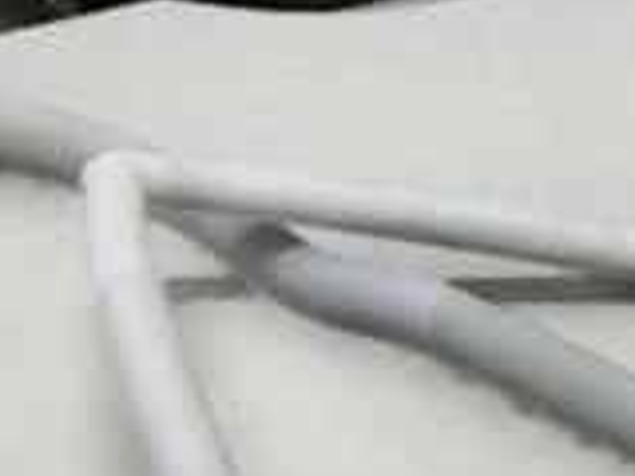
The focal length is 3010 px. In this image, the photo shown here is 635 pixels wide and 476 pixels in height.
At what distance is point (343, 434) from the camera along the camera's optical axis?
35.9 centimetres

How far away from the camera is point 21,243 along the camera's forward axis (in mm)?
426

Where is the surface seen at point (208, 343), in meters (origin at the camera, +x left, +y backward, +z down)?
(0.014, -0.388, 0.014)

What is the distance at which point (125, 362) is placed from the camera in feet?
0.991

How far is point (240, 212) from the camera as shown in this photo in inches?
15.34

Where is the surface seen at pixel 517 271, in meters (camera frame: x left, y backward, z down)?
(-0.026, -0.398, 0.004)

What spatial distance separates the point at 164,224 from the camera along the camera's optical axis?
42.5 centimetres

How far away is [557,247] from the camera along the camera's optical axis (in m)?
0.382

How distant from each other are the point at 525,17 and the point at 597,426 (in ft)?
0.523

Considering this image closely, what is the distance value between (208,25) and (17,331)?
12.2 cm

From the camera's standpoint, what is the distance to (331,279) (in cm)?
38.3

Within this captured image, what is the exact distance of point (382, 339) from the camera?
0.381m

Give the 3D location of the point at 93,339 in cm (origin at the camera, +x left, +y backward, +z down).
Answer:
(2.9, -39.3, 1.3)

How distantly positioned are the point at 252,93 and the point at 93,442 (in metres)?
0.121

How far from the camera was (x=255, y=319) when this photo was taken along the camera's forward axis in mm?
393
